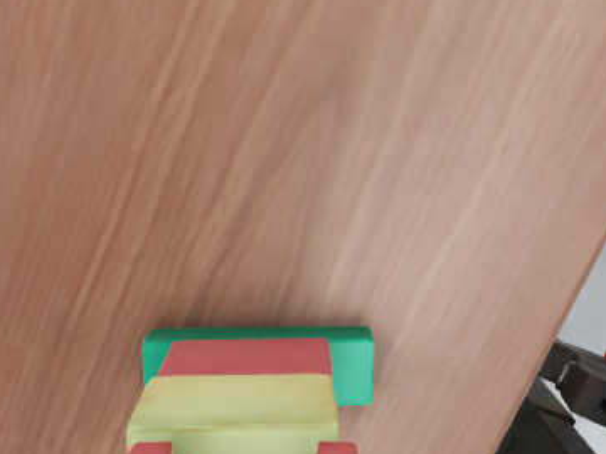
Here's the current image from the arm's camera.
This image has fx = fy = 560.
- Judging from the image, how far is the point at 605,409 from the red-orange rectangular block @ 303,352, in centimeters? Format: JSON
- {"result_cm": 18.2}
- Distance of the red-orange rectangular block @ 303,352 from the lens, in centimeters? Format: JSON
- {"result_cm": 20.8}
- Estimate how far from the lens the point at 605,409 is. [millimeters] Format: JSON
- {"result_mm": 293}
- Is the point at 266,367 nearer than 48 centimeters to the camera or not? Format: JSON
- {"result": true}
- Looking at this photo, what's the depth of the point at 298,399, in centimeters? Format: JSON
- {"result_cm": 17.6}
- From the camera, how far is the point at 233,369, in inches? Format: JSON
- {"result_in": 7.7}
